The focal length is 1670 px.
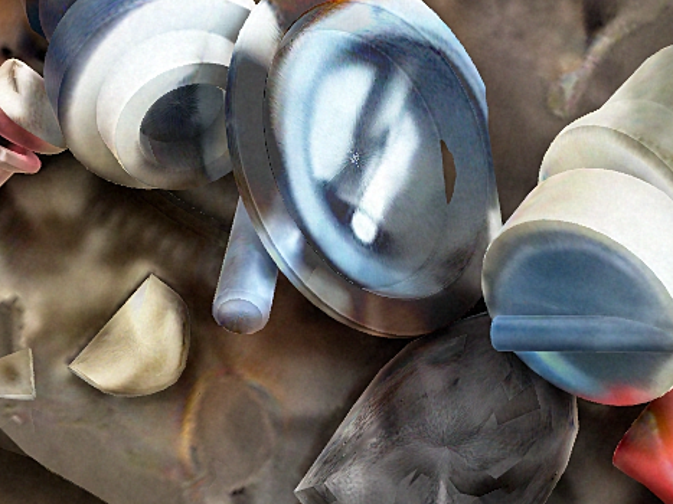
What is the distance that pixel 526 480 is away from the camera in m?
0.486

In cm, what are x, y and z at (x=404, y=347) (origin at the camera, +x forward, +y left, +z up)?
(53.3, -2.2, -3.1)

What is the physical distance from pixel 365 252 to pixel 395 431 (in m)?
0.059

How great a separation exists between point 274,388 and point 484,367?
65 mm

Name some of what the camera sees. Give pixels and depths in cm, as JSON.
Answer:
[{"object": "cream half-round fragment", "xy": [139, 340], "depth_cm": 52.2}, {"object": "shiny oval lid", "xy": [314, 159], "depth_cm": 51.0}]

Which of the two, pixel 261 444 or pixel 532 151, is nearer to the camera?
pixel 261 444

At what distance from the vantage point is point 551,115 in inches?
21.58

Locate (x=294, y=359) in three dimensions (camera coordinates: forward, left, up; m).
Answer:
(0.518, 0.013, -0.033)

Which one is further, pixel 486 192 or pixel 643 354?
pixel 486 192

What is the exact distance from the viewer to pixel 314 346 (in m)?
0.522

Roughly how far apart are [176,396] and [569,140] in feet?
0.480

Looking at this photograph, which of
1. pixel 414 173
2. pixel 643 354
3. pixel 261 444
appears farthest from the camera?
pixel 414 173

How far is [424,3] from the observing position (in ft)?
1.778

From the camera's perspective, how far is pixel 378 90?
1.759 ft

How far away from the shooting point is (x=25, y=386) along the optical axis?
0.515 meters

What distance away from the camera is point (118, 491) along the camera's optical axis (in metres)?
0.502

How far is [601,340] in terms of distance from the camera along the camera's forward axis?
1.509ft

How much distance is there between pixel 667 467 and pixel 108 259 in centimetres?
19.3
